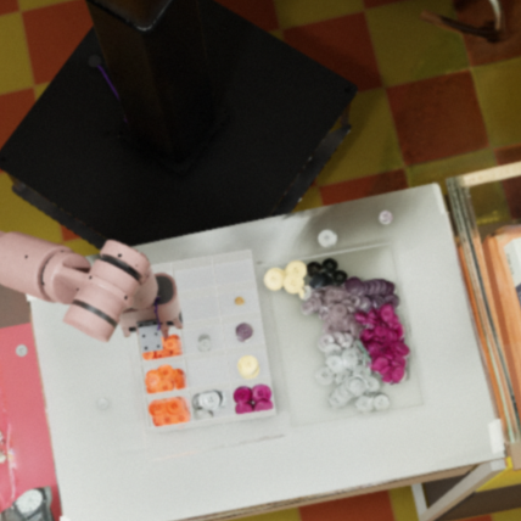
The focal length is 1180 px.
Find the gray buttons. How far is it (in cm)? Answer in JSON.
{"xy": [214, 397], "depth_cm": 166.5}
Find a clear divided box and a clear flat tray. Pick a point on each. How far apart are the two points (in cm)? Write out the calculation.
Clear divided box: pixel (217, 367), depth ≈ 169.5 cm
Clear flat tray: pixel (295, 376), depth ≈ 168.1 cm
Offset in the image plane ≈ 11.1 cm
Depth offset = 169.5 − 168.1 = 1.4 cm
Distance = √(offset in the image plane² + depth offset²) = √(11.1² + 1.4²) = 11.2 cm
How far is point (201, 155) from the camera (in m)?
2.499
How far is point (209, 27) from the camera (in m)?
2.554
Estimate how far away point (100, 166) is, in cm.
251.8
